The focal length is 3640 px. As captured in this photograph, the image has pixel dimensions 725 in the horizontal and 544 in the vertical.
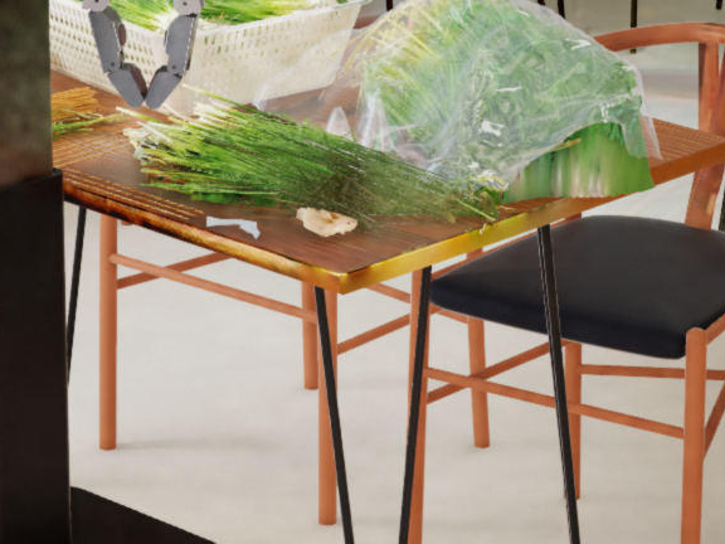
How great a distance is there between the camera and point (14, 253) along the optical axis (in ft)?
13.988

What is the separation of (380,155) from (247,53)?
1.261 feet

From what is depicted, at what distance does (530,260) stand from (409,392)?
9.71 inches

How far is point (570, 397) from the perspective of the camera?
208.81 inches

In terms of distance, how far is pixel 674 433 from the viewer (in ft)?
15.744

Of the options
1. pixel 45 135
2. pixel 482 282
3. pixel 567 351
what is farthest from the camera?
pixel 567 351

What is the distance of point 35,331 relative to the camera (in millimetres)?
4320

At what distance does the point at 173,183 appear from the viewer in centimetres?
434.8

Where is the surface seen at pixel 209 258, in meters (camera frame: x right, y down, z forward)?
(-0.234, -0.020, 5.568)

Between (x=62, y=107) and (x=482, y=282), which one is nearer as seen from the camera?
(x=62, y=107)

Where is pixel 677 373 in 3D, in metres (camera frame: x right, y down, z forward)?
(0.451, 0.145, 5.217)

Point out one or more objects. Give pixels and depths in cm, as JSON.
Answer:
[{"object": "chair", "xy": [638, 276], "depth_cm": 493.6}, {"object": "beige scrap", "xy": [324, 224], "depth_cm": 417.0}, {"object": "loose green onion leaves", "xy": [92, 121], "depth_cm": 457.1}]

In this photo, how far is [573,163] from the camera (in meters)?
4.327

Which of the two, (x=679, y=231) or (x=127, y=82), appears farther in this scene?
(x=679, y=231)

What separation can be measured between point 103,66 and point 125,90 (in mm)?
39

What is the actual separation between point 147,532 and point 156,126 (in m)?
0.540

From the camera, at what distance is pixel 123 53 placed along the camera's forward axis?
173.95 inches

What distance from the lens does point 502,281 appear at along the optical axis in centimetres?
492.4
